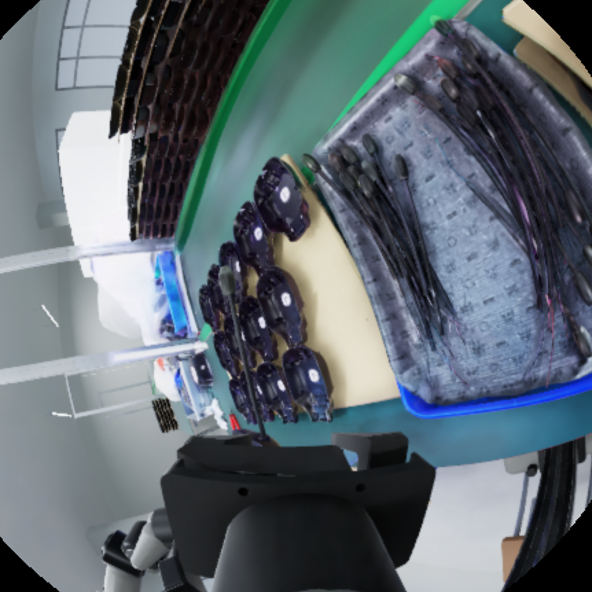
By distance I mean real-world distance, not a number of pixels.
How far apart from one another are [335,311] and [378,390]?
118 mm

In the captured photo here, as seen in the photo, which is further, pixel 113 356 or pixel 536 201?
pixel 113 356

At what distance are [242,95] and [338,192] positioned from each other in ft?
1.450

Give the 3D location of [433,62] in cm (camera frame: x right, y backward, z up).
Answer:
(13.9, -15.2, 22.3)

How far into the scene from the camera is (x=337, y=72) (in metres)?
0.277

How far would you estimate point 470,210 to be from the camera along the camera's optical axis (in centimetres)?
18.5

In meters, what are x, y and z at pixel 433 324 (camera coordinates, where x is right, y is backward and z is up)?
(0.137, -0.233, -0.029)

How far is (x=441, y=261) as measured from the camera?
0.218 metres

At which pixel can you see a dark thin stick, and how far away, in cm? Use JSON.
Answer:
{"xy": [473, 98], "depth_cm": 13.4}

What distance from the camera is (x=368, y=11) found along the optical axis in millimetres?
197

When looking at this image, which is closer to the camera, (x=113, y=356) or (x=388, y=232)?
(x=388, y=232)

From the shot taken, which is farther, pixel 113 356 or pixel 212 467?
pixel 113 356

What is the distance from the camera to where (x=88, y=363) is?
24.08 inches

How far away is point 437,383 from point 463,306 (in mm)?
87

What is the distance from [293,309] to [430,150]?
0.289 metres

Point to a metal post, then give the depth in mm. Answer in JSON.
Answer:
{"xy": [98, 359], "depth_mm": 639}

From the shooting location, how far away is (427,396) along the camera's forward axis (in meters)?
0.234

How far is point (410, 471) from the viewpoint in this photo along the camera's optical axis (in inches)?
2.85

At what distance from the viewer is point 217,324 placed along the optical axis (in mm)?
620

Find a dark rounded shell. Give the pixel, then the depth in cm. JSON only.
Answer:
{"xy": [263, 247], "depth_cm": 42.9}
